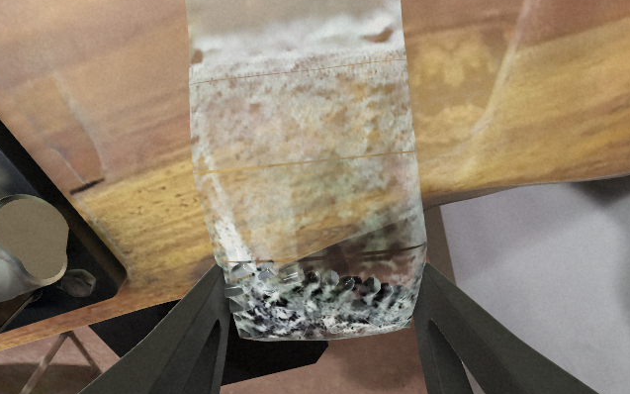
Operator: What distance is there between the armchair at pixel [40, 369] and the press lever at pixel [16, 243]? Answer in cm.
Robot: 141.9
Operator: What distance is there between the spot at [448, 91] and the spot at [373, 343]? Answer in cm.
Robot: 133.6
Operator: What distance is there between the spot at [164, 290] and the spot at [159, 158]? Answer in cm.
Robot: 7.6
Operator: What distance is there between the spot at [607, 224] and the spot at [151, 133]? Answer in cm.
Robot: 28.0
